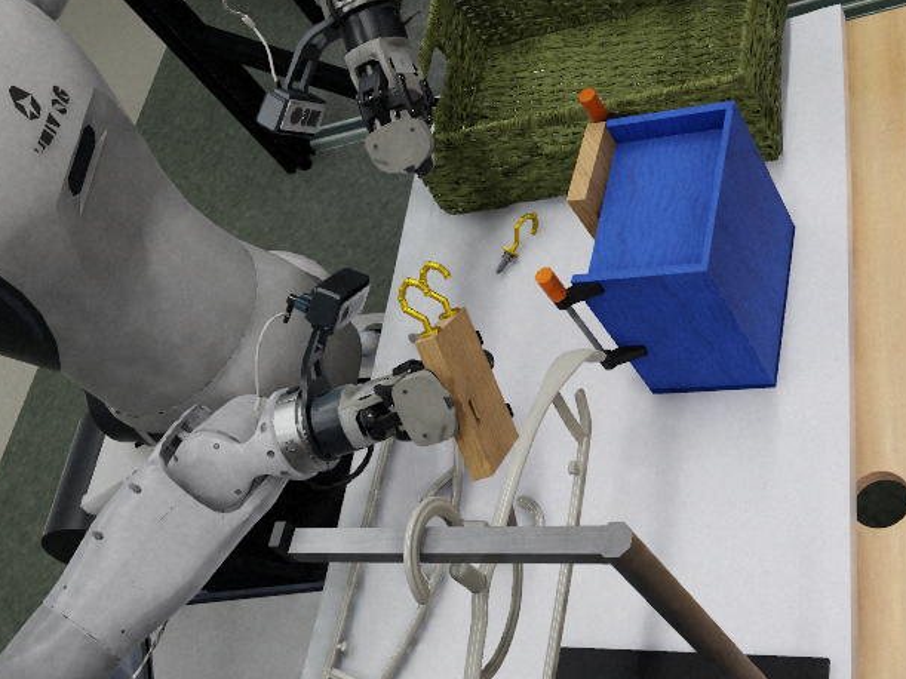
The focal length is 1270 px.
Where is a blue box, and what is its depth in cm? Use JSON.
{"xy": [687, 178], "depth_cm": 104.7}
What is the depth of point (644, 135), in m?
1.090
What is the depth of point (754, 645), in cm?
96.4
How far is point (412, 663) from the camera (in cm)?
109.6
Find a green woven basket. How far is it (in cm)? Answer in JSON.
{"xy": [543, 177], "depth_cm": 130.7}
